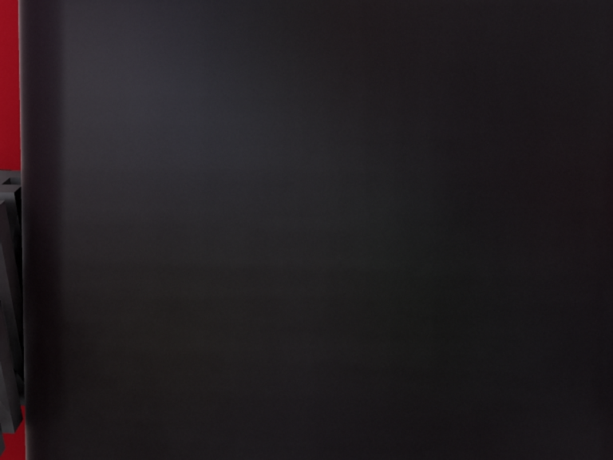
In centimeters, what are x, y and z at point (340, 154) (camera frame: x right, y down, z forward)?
(0.3, -0.6, 6.2)

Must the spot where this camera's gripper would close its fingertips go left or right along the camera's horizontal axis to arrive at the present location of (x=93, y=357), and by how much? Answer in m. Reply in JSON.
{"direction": "left", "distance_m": 0.021}

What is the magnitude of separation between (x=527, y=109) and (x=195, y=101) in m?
0.028

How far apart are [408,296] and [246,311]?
0.014 meters

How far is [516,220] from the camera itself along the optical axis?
6.2cm

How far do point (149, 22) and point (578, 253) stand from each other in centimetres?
4.1

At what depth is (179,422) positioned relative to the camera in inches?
2.51

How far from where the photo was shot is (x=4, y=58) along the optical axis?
0.101 meters

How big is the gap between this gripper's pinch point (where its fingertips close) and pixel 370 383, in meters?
0.015

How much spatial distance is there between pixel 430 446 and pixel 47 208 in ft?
0.128

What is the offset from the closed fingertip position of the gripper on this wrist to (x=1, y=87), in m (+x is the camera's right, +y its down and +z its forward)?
(-0.044, -0.023, 0.026)

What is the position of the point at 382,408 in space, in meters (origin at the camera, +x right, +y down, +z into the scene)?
(0.007, 0.015, 0.063)

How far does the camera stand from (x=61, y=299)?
63 millimetres

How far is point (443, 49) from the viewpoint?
0.061m

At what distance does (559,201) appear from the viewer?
62 millimetres

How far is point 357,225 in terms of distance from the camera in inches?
2.45

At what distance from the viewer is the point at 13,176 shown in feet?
0.226

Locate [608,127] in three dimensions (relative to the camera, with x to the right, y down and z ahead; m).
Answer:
(0.025, -0.009, 0.061)

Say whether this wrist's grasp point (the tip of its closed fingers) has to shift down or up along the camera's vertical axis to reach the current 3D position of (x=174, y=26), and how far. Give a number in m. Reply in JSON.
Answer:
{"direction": "up", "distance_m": 0.020}

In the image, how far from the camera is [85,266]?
63 millimetres

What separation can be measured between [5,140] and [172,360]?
0.173 feet
